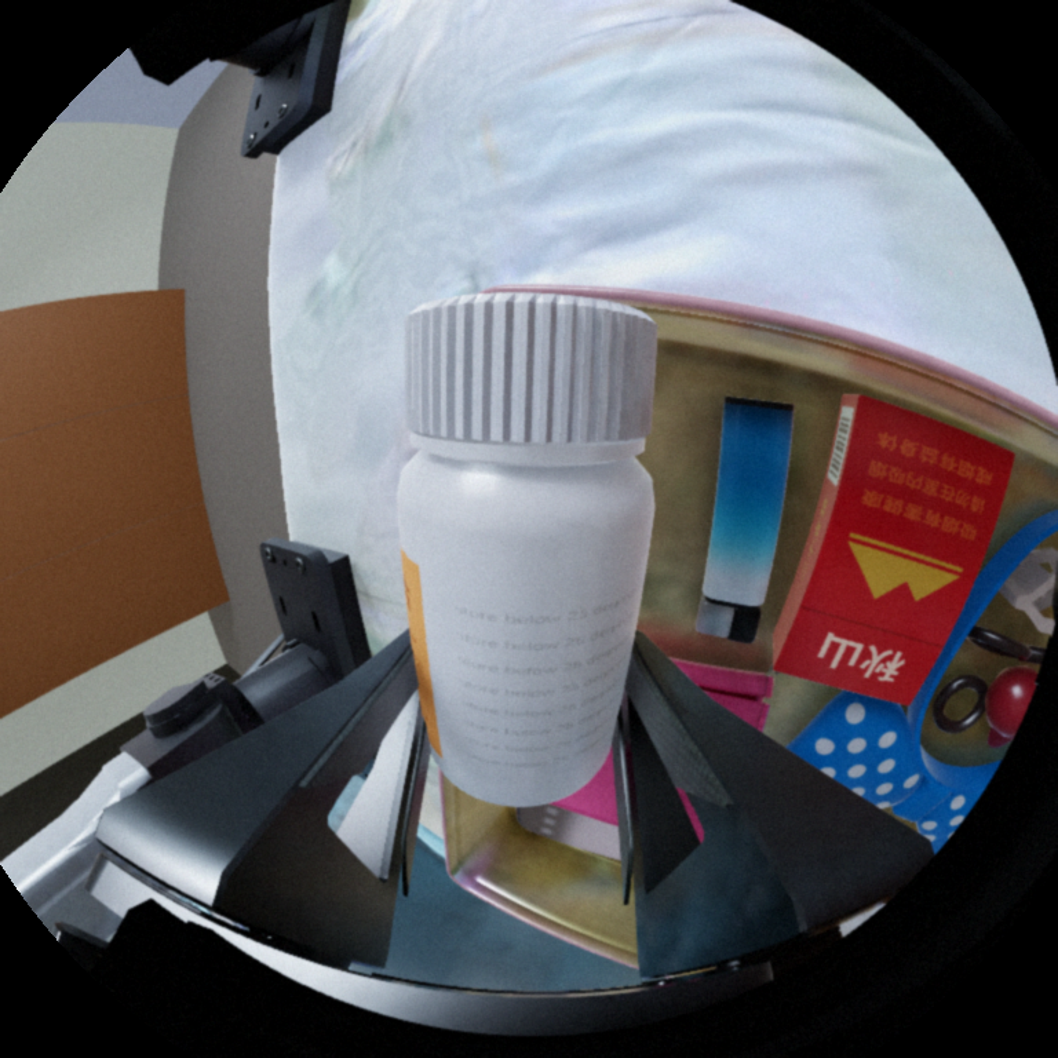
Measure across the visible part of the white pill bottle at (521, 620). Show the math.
Real size ≈ 4.1 cm
Edge pixels: (407, 616), (636, 624)
Size in the image = √((636 - 407)² + (624 - 616)²) = 229 px
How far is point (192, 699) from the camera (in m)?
0.162
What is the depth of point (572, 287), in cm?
7.6
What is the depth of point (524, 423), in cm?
5.5
